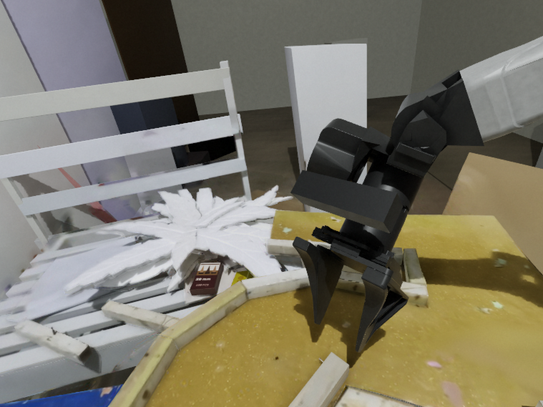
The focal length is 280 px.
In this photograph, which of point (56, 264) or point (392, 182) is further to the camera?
point (56, 264)

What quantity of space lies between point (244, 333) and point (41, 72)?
5.010 ft

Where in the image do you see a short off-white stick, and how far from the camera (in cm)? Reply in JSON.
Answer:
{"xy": [82, 349], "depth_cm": 54.5}

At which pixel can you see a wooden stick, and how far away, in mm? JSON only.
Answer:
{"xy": [135, 317], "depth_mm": 592}

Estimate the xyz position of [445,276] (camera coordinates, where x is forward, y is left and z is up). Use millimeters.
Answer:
(504, -312, -131)

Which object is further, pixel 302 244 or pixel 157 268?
pixel 157 268

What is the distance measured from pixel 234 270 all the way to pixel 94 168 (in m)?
1.277

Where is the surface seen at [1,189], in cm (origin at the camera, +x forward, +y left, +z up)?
(96.2, 92.8, 4.7)

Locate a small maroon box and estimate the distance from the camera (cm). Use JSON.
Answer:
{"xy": [209, 275], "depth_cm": 68.7}

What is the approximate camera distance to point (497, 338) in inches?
14.81

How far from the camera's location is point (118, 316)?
61.7 cm

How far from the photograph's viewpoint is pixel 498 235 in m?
0.606

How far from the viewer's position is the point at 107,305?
2.064 ft

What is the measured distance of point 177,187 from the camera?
76.71 inches

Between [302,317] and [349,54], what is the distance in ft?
3.536

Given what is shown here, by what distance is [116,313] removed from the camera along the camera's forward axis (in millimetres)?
613

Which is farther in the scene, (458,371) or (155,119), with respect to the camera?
(155,119)

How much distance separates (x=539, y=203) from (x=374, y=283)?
0.962 metres

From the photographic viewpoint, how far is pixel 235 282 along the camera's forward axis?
0.673m

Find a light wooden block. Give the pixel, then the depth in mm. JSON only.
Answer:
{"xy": [333, 373], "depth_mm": 341}

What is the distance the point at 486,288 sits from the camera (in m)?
0.465
